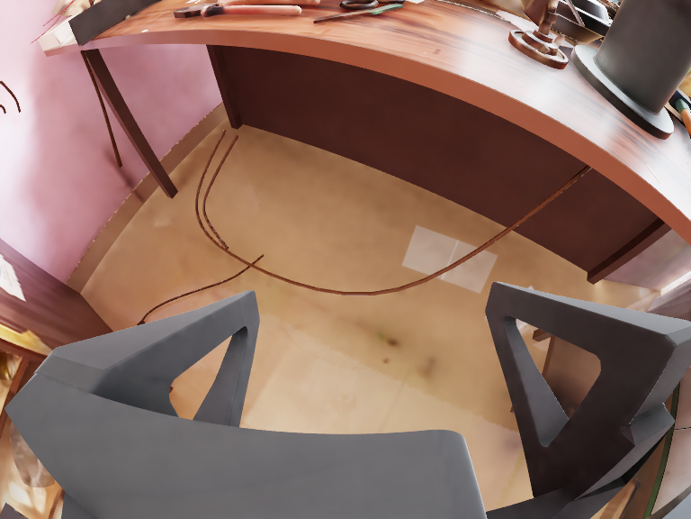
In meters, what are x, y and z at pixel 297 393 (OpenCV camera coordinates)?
(-0.133, 0.368, 0.777)

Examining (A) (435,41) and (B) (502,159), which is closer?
(A) (435,41)

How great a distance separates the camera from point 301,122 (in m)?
1.093

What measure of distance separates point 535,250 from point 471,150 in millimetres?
467

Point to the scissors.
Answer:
[396, 3]

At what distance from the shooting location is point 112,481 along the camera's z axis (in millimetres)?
22

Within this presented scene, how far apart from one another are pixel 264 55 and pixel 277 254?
0.703 meters

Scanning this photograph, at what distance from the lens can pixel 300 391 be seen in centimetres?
78.0

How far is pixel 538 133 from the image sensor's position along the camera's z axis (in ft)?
0.604

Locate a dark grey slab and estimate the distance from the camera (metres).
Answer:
(116, 13), 0.302 metres

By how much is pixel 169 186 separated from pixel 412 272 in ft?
3.141

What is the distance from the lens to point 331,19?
0.222 m

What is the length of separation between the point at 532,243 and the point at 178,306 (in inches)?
49.92

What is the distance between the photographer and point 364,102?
88.5 centimetres

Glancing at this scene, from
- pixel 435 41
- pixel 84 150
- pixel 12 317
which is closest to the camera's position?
pixel 435 41

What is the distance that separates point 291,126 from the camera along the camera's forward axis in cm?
114.2

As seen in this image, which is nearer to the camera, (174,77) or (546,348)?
(546,348)

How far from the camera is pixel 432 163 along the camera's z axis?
0.970m

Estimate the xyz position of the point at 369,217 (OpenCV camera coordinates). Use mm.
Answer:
(81, -143, 1032)
